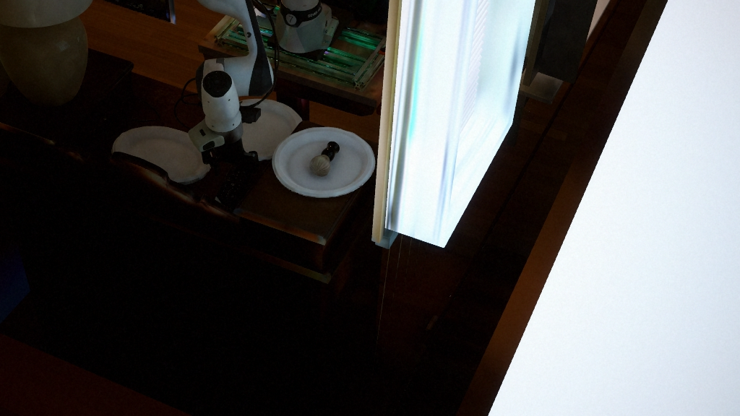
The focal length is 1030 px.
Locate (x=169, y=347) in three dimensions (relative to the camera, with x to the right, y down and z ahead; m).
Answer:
(-0.597, 0.417, 3.063)

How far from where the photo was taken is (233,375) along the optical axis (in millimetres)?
3017

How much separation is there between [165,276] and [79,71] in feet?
1.97

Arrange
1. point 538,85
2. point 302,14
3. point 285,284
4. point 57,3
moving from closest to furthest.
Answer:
point 57,3, point 285,284, point 302,14, point 538,85

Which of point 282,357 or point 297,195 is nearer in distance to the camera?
point 297,195

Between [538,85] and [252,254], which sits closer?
[252,254]

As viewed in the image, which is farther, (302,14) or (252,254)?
(302,14)

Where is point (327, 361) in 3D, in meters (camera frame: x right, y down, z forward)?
(-0.117, 0.426, 2.855)

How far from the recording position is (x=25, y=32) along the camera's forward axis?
254.1 cm

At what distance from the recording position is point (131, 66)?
285.7 cm

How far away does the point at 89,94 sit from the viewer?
275.3 centimetres

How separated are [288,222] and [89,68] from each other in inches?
31.68

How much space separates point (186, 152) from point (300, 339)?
1.931ft

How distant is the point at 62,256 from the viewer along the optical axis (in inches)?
117.13

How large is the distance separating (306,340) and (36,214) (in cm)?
84.5

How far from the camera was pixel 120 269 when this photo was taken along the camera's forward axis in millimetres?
2894

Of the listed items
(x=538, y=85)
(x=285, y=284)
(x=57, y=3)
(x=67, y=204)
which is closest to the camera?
(x=57, y=3)

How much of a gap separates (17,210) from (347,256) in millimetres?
974

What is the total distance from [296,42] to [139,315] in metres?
0.93

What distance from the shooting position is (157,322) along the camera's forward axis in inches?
117.96

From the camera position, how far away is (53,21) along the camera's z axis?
8.062 ft

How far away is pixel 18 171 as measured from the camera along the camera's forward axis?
9.127ft

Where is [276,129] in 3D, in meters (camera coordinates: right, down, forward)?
(-0.261, -0.219, 2.867)
